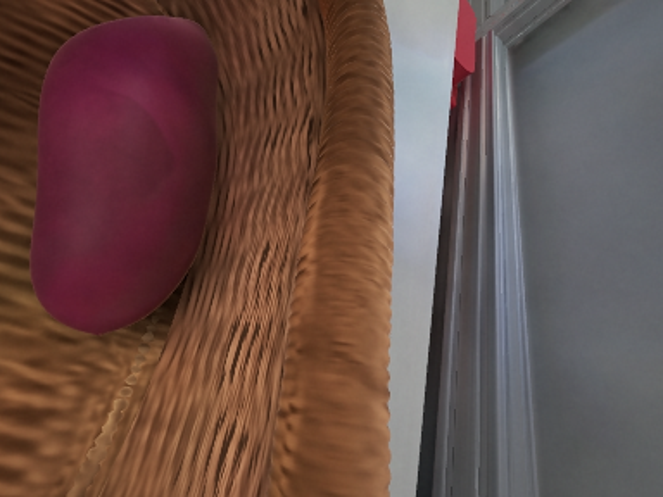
Q1. Compared with the spot at pixel (x=119, y=211), is the spot at pixel (x=220, y=99) closer to the camera? True or false?
A1. false

Q2. Give the depth of the purple vegetable at pixel (x=142, y=195) relative to the camera.
A2. 0.060 m

Q3. How far is the spot at pixel (x=441, y=451) from where the picture was taken?
A3. 0.300 m

Q4. Need to know the nearer one: the spot at pixel (x=66, y=66) or the spot at pixel (x=503, y=397).
A4. the spot at pixel (x=66, y=66)

Q5. How much distance separates the camera from the spot at pixel (x=465, y=373)?
A5. 0.322 m

Q6. what is distance between the purple vegetable at pixel (x=142, y=195) and the spot at pixel (x=225, y=49)
A6. 0.091 m

Q7. Find the distance between the spot at pixel (x=225, y=49) and the camera.
A7. 0.116 m

